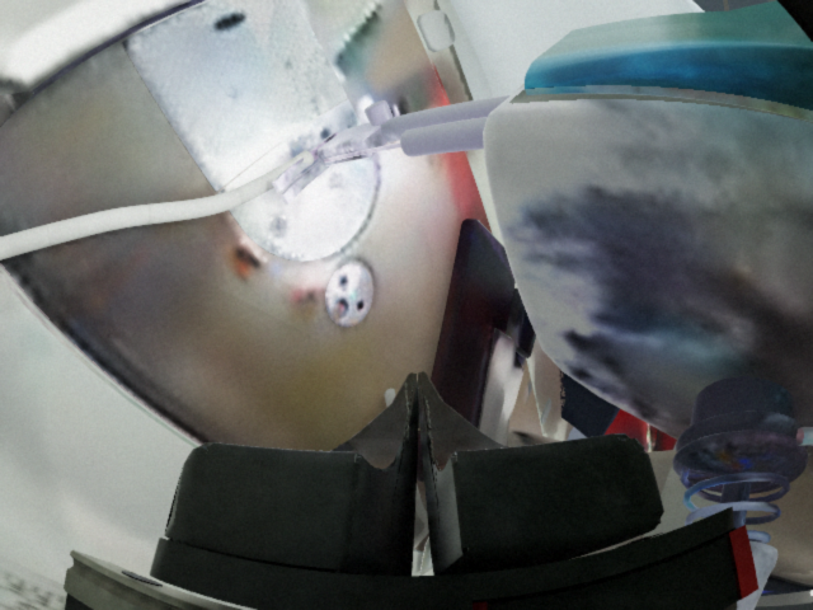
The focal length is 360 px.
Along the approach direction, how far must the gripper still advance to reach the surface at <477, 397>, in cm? approx. 3.0 centimeters
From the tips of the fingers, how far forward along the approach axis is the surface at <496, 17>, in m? approx. 0.116 meters
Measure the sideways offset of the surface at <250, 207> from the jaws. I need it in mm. left by 49 millimeters
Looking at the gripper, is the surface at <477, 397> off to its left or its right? right
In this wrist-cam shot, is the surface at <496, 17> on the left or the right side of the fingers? right
